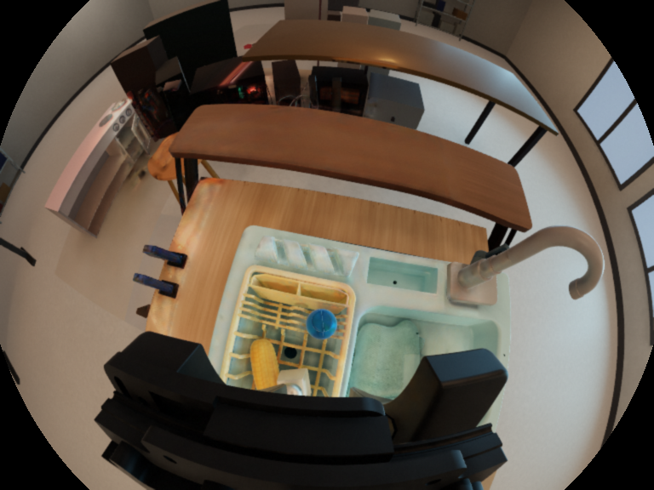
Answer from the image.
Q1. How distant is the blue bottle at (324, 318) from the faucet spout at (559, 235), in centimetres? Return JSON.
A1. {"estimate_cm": 21.0}

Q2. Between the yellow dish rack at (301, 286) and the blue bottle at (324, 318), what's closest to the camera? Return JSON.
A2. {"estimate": "blue bottle"}

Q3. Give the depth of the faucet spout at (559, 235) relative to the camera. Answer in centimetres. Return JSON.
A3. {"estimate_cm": 12.3}

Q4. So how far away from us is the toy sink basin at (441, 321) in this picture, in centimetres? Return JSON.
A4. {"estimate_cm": 30.1}

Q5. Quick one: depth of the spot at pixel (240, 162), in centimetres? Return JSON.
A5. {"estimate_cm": 32.6}

